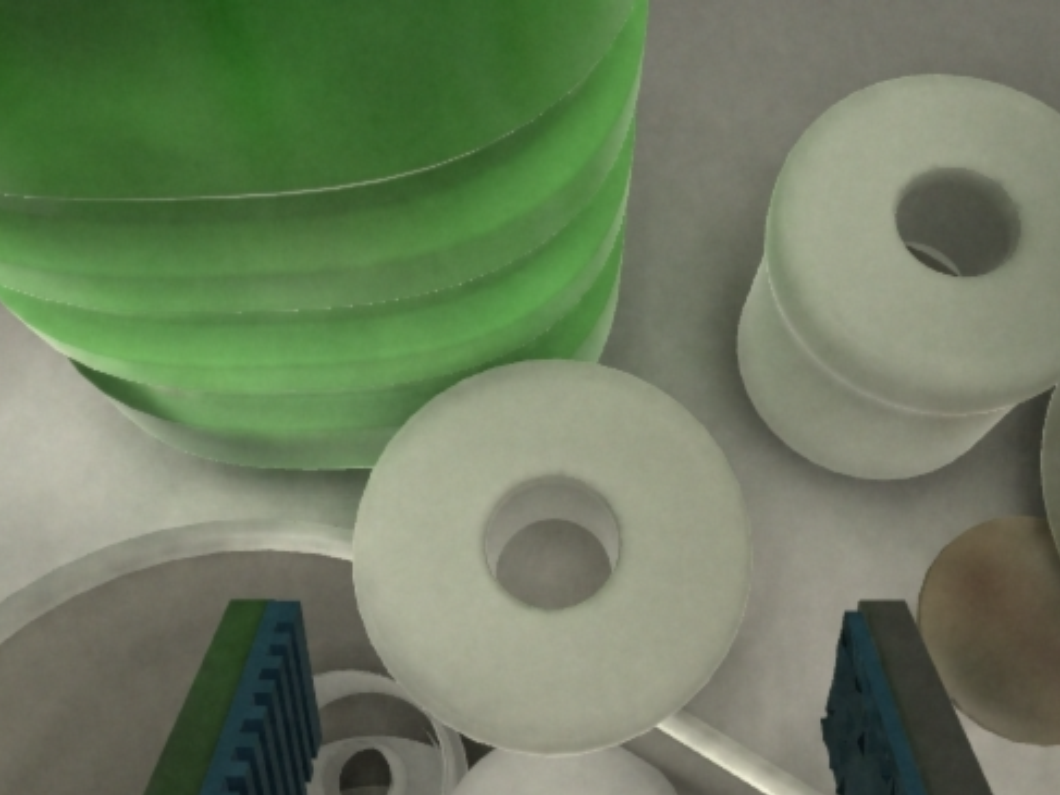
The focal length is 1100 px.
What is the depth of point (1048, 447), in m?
0.200
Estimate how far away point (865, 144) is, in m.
0.175
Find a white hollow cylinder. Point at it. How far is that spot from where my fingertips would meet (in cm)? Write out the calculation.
Where the fingertips would meet: pixel (567, 672), depth: about 14.4 cm
White hollow cylinder: pixel (612, 663), depth: about 14.8 cm
Ahead = object depth - fingertip depth = 14.8 - 14.4 = 0.4 cm
Right of the fingertips: about 0.6 cm
Down from the fingertips: about 0.0 cm
Total distance = sqrt(ahead^2 + right^2 + down^2) = sqrt(0.4^2 + 0.6^2 + 0.0^2) = 0.7 cm
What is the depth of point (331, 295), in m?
0.133
